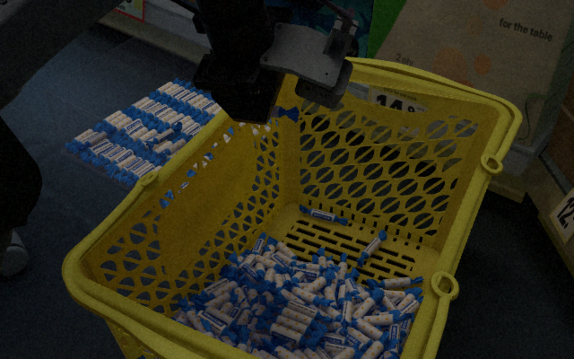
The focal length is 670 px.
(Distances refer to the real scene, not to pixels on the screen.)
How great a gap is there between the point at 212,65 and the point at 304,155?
1.169 ft

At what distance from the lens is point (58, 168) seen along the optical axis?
1.032m

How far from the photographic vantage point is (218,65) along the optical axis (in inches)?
23.86

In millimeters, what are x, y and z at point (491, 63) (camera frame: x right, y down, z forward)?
(270, -154, 893)

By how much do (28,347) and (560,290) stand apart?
66.3 centimetres

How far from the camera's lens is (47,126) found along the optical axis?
1117mm

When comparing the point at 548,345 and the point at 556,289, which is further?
the point at 556,289

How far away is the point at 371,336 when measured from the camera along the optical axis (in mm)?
745

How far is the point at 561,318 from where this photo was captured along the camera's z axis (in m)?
0.839

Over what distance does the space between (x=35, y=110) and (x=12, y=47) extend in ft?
2.605

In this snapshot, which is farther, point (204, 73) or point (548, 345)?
point (548, 345)

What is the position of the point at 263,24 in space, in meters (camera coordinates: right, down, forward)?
(-0.020, -0.132, 0.575)

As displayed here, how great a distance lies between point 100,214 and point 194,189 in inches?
11.17

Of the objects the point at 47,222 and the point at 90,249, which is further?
the point at 47,222

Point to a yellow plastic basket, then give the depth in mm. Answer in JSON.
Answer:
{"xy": [478, 153], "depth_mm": 831}

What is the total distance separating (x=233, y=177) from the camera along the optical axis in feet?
2.652

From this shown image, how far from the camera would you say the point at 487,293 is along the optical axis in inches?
34.09

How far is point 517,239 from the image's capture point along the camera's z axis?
3.111 feet
